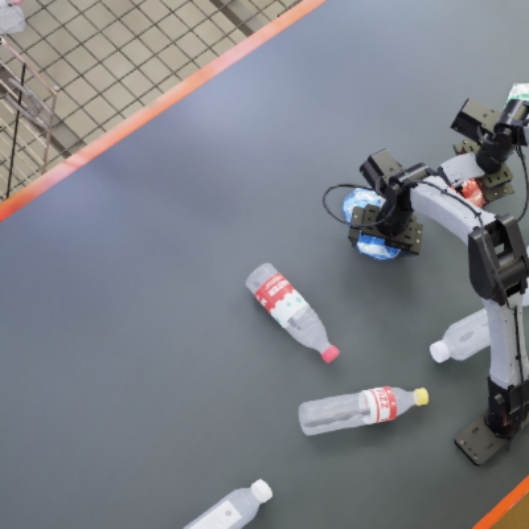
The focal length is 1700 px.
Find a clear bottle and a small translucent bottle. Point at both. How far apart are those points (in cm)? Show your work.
Clear bottle: pixel (269, 283), depth ≈ 312.6 cm
Small translucent bottle: pixel (476, 328), depth ≈ 319.9 cm
Difference in the image plane ≈ 39.4 cm
Depth difference = 319.9 - 312.6 = 7.3 cm
Straight-line distance = sqrt(difference in the image plane^2 + depth difference^2) = sqrt(39.4^2 + 7.3^2) = 40.1 cm
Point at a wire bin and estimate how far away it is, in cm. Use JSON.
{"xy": [65, 135], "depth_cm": 387.5}
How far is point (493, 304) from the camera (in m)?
2.96
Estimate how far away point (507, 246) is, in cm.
297.1
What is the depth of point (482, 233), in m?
2.88
